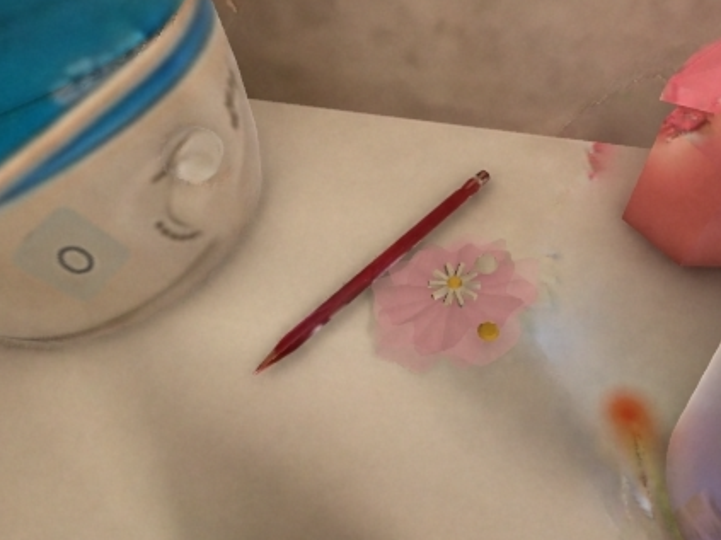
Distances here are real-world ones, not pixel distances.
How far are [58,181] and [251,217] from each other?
0.11 metres

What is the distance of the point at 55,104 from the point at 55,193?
29 millimetres

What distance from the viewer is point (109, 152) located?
0.18m

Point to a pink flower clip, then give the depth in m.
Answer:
(474,319), 0.210 m

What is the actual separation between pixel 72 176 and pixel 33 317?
73mm

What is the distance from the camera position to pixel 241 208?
262mm

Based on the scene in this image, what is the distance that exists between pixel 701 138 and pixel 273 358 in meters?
0.21

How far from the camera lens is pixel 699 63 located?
7.19 inches

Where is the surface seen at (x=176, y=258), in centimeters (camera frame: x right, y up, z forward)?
(-7.7, 0.6, 23.3)

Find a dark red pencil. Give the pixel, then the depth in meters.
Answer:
(375,266), 0.237 meters

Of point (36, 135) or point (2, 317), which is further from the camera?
point (2, 317)

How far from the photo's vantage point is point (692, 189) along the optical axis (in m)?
0.19

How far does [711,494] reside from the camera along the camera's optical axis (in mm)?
124

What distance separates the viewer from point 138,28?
0.18 metres

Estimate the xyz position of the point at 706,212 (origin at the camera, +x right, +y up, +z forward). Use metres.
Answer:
(0.157, 0.026, 0.189)

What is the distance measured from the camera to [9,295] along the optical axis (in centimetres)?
20.3

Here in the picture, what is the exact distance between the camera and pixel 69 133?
0.17 m
